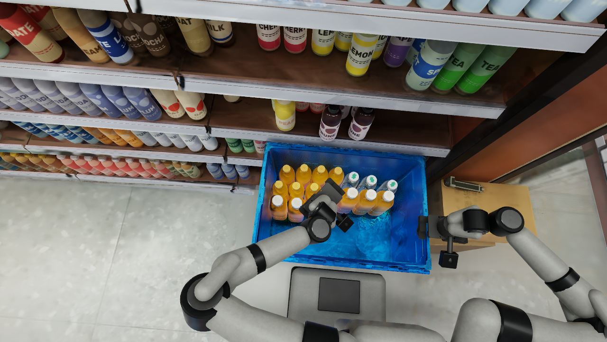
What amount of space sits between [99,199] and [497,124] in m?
1.995

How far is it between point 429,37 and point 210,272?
61.2 cm

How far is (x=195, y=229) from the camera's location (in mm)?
1740

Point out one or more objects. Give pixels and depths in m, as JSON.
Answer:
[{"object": "latte drink bottle", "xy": [110, 37], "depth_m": 0.739}, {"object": "yellow drink bottle", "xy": [285, 118], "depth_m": 1.022}, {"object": "prune juice bottle", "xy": [329, 116], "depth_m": 0.952}]

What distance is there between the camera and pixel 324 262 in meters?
0.986

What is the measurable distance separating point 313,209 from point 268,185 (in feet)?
1.301

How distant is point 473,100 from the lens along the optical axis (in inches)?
31.81

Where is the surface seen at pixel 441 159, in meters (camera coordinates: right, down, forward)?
(0.536, -0.043, 1.179)

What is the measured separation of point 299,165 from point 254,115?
0.277 metres

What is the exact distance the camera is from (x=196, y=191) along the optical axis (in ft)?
5.957

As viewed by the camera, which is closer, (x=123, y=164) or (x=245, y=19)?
(x=245, y=19)

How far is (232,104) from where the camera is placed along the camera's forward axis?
1.145 metres

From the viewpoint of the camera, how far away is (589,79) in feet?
2.126

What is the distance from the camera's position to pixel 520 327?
22.69 inches

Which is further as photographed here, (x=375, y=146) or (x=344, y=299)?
(x=344, y=299)

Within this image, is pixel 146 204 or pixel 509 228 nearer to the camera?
pixel 509 228

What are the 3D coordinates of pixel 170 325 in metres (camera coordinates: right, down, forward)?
(-0.690, 0.798, 1.573)

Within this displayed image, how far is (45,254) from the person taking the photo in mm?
1669
